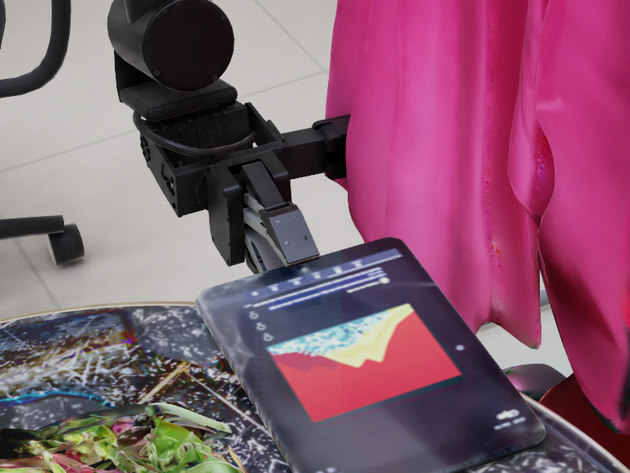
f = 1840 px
<question>Compute the depth of the black tablet at (397,365) in camera coordinates. [m] A rough figure will do.</question>
<answer>roughly 1.3 meters</answer>
<question>Please give distance of the leaf at (57,440) from the office chair at (66,245). [m] A rough figure will do.</question>
<answer>roughly 1.4 meters</answer>
<question>Which one is more distant from the lens: the leaf at (57,440) or the office chair at (66,245)?</question>
<answer>the office chair</answer>
<question>Hey, which is nearer the camera, pixel (151,305) or pixel (182,470)?</question>
<answer>pixel (182,470)</answer>
